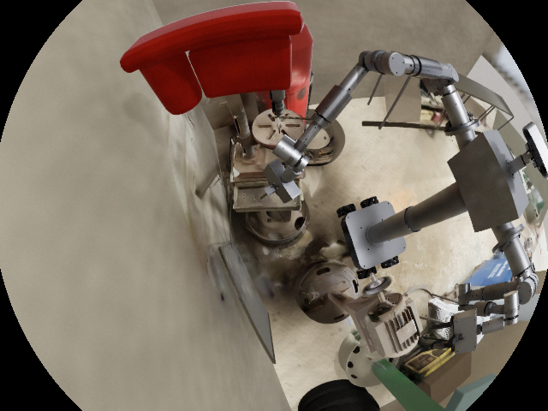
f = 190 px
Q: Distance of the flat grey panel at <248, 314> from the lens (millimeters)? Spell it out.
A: Nine hundred twenty-eight millimetres
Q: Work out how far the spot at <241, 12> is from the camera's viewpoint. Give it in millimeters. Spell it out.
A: Two hundred fifty-one millimetres
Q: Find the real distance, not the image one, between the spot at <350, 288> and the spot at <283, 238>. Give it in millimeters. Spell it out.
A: Six hundred seventy-four millimetres
